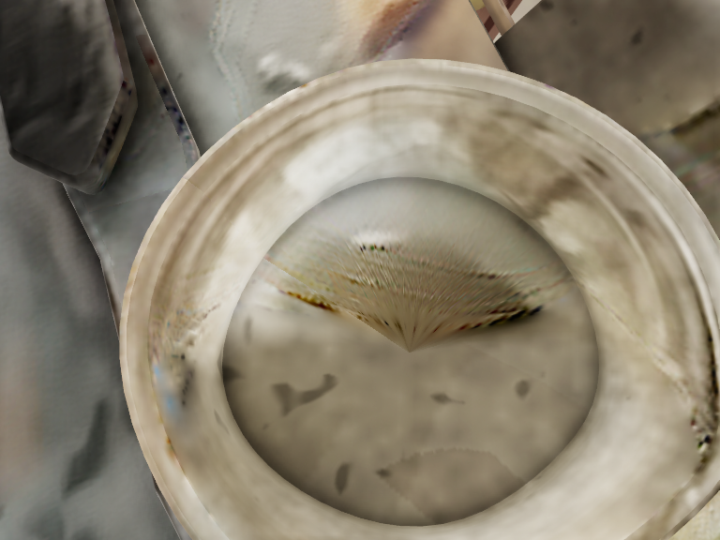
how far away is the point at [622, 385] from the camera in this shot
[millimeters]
The depth is 197mm.
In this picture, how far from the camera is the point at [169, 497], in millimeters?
157mm from the camera.
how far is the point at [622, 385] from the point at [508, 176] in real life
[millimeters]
Just about 54mm.
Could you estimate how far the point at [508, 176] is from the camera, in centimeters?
I'd say 19cm.
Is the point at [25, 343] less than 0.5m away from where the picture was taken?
Yep
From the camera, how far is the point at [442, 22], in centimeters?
27cm from the camera.
